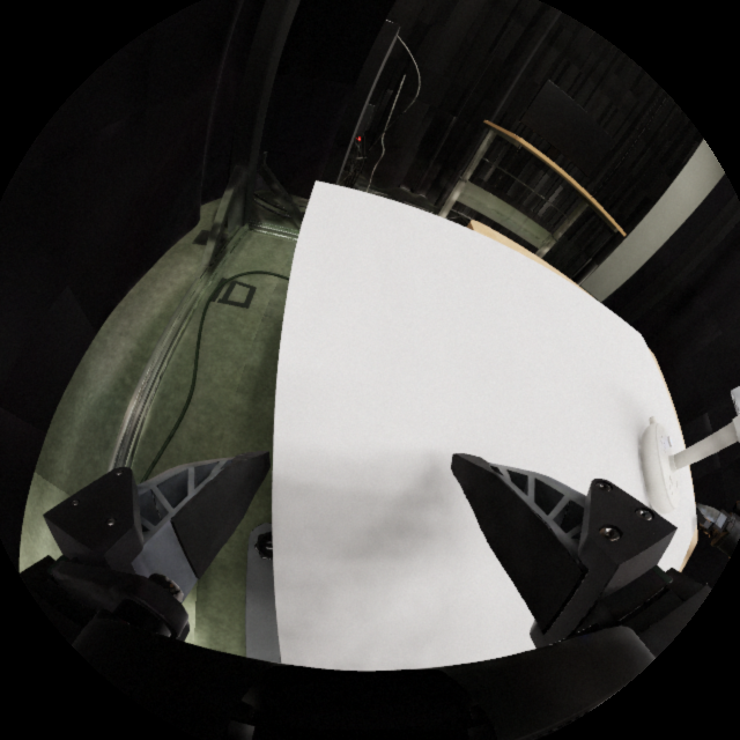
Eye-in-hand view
The Euclidean distance from pixel 315,505 to the white desk lamp near 658,483 measures 349 millimetres.
Measured from the camera, the farther of the white desk lamp near 658,483 and pixel 259,205 is pixel 259,205.
Measured from the camera, the farther of pixel 542,396 and pixel 412,461 is pixel 542,396.
The straight-line distance between pixel 542,396 and pixel 384,446 is 136 millimetres.
Pixel 315,505 lies at roughly 99 millimetres from the camera.
Pixel 426,430 sits 133 millimetres from the camera.
Of the two, pixel 384,446 and pixel 205,308, the one nearest the camera is pixel 384,446.
